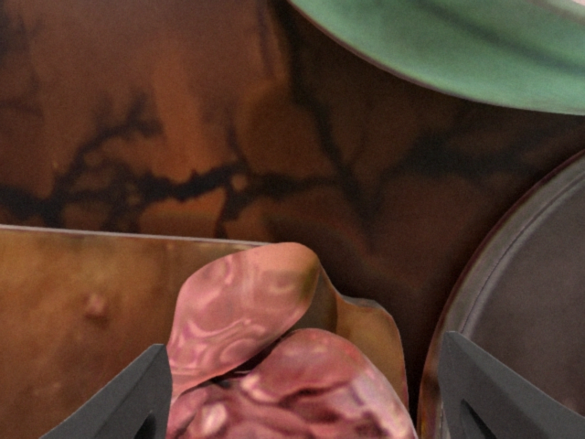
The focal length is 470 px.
Operator: Find the depth of the point at (340, 16). Give it in centimeters.
Robot: About 10.9 cm.
Operator: what is distance of the point at (288, 325) to the camera
Give it in centimeters.
Robot: 16.1 cm or so.
Operator: what's the real distance the point at (357, 45) to the point at (13, 417)
Give it in centimeters.
Robot: That's roughly 18.1 cm.
Operator: How long would a straight line from the point at (545, 225) to the point at (321, 314) be? Give it in centimeters.
Robot: Close to 10.1 cm.
Operator: Tell me the distance from the camera to the point at (13, 417). Give it in centimeters.
Robot: Maybe 18.0 cm.
Operator: Can you tell how far the point at (545, 225) is from the camera? Give it in centimeters.
Robot: 19.6 cm.
